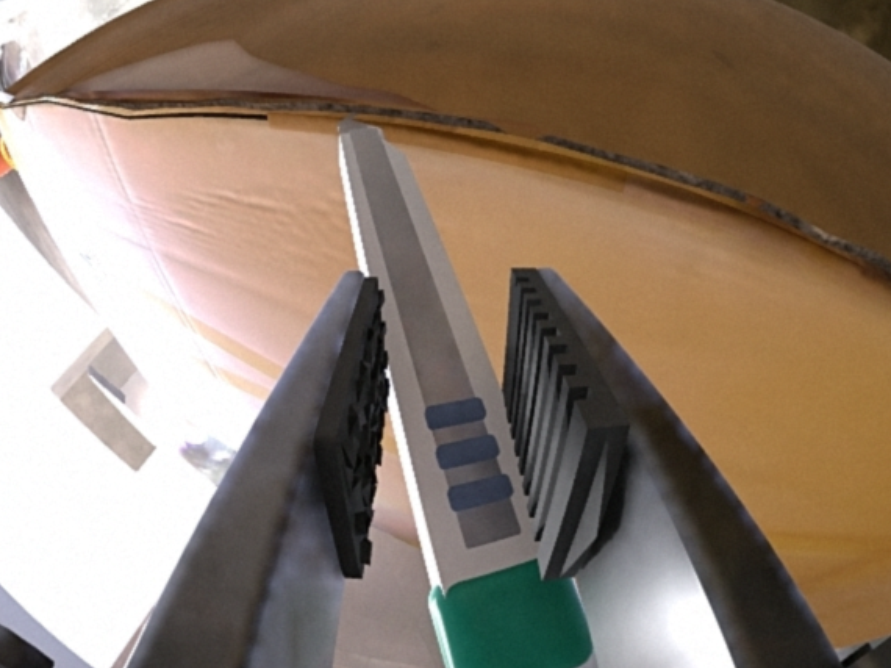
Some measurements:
Ignoring sideways offset, the brown cardboard panel at x=832, y=177 is ahead of the fingertips along the gripper's pointing direction by 1.9in.
Compared with the jaws, the brown cardboard panel at x=832, y=177 is off to the right.
Relative to where the jaws point in the wrist view, the brown cardboard panel at x=832, y=177 is 1.3in up.
